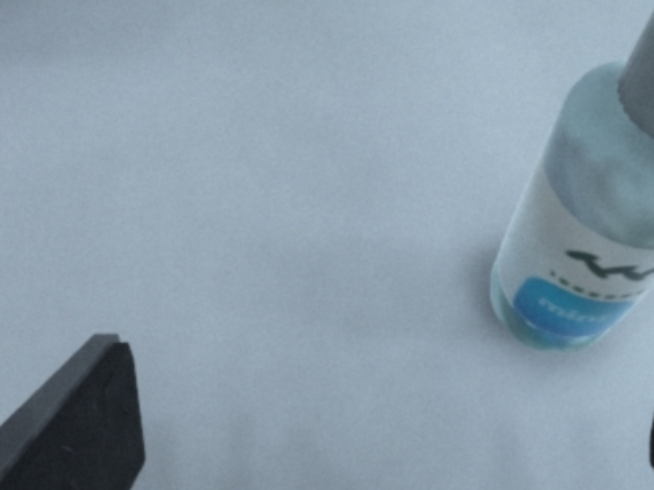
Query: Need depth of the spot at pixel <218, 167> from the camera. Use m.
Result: Estimated at 0.226 m.
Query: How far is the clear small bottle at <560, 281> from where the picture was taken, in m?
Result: I'd say 0.150 m.
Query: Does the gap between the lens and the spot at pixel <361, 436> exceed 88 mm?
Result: Yes
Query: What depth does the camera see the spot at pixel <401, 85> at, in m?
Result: Looks like 0.240 m.
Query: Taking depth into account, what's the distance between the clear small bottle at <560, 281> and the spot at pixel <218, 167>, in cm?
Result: Looks like 12.8 cm.
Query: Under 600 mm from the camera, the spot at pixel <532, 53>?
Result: Yes
